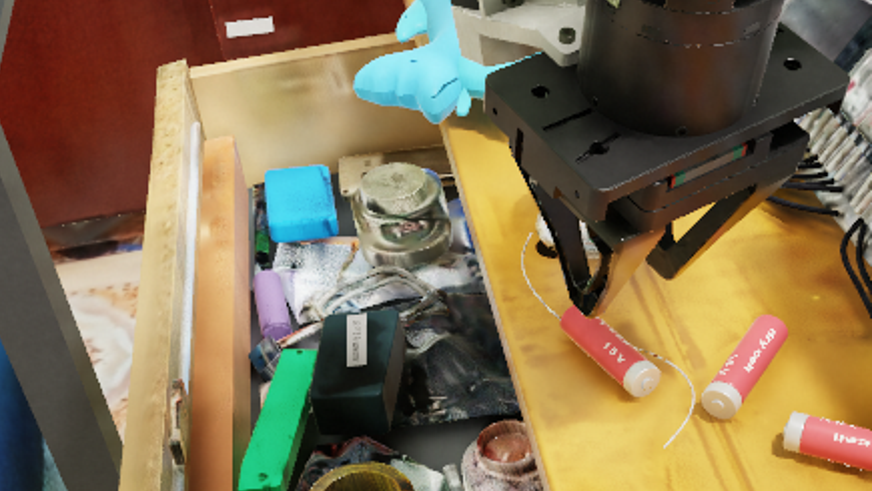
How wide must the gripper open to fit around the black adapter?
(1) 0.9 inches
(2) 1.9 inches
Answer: 2
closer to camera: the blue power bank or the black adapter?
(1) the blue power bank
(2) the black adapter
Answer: 2
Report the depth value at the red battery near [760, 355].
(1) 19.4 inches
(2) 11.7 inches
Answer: 1
